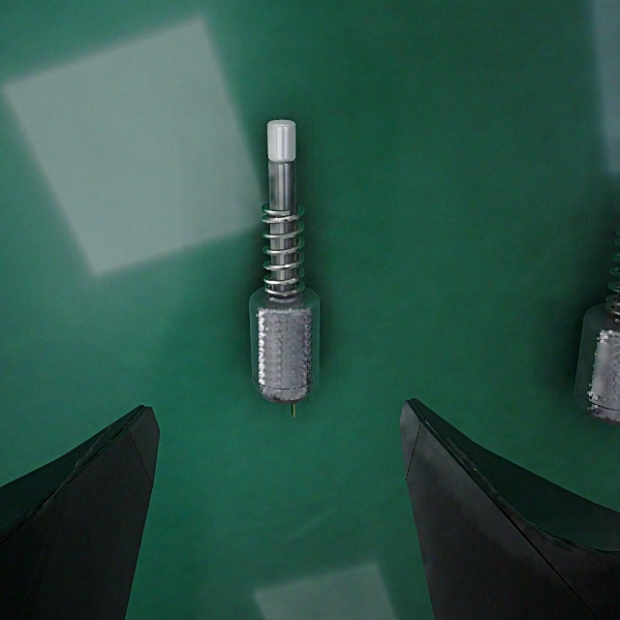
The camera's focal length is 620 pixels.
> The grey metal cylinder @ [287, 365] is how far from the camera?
~18.3 centimeters
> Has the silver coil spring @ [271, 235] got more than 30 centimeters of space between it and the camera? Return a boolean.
false
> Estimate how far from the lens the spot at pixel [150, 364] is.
~20.6 centimeters
